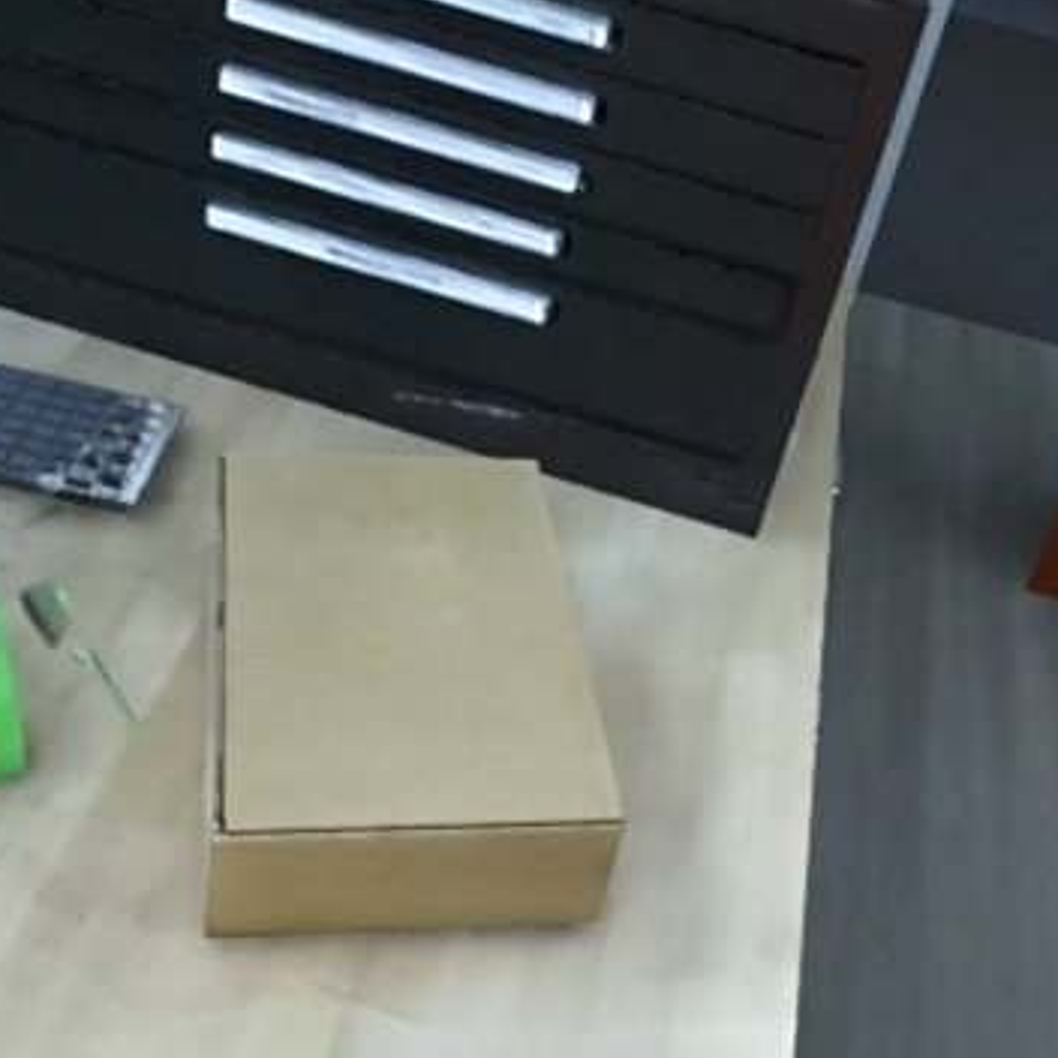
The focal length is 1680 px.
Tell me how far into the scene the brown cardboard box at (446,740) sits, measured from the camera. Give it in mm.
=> 908
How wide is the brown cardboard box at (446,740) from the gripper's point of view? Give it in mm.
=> 213
